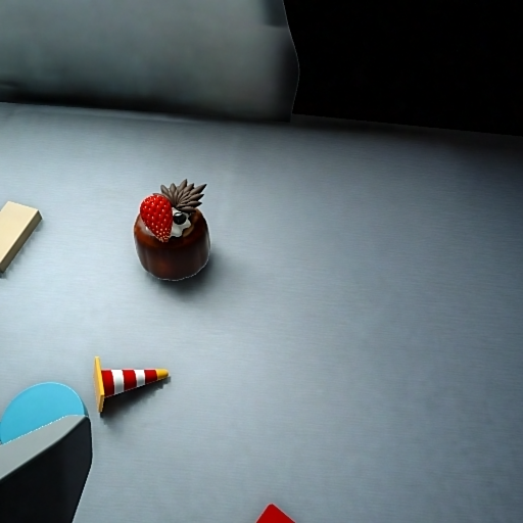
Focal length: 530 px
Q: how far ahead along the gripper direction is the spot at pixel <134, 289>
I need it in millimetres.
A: 298 mm
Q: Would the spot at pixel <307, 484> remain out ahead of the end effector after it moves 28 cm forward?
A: no
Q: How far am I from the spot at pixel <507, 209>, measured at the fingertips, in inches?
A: 17 in
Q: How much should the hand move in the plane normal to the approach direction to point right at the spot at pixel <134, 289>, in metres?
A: 0.11 m left and 0.04 m down
